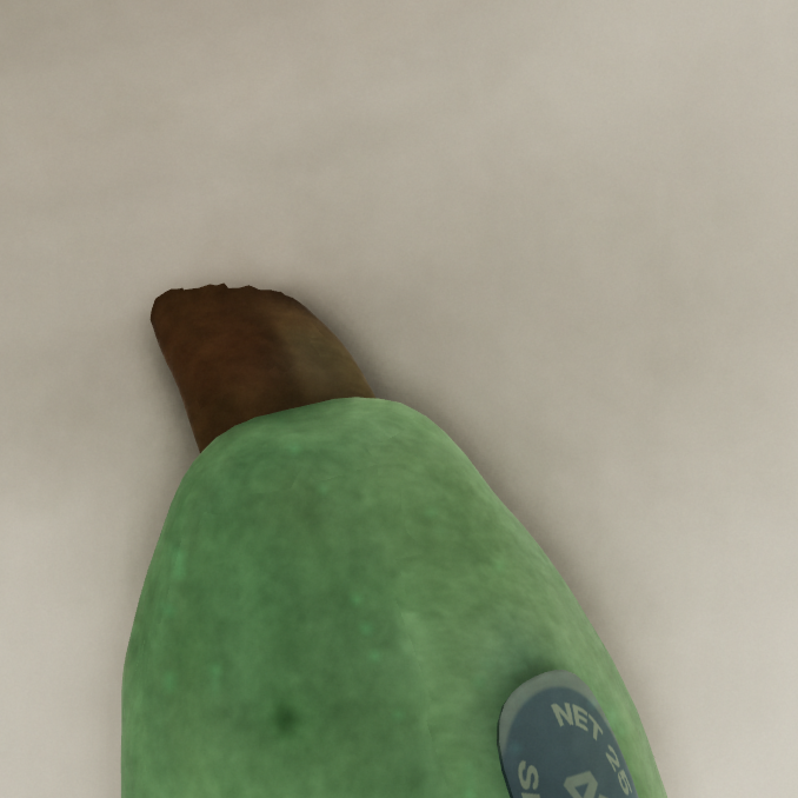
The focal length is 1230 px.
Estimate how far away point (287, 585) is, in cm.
12.2
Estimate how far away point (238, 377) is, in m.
0.142
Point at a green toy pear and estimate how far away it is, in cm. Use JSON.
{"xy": [479, 720], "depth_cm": 11.7}
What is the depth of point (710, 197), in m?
0.153
